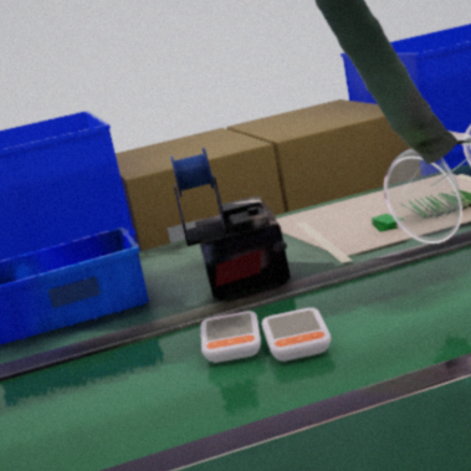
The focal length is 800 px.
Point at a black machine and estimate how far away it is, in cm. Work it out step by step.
Location: (230, 252)
Endpoints: (183, 230), (272, 208)
Apparent size = √((272 - 183)² + (230 - 208)²) = 92 px
Actual size ≈ 13.9 cm
Depth = focal length × actual size / apparent size = 800 × 13.9 / 92 = 120.9 cm
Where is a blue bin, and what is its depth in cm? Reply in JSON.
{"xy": [70, 298], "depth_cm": 113.7}
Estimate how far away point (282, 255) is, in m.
1.122
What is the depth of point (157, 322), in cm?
108.6
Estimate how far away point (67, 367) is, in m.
1.014
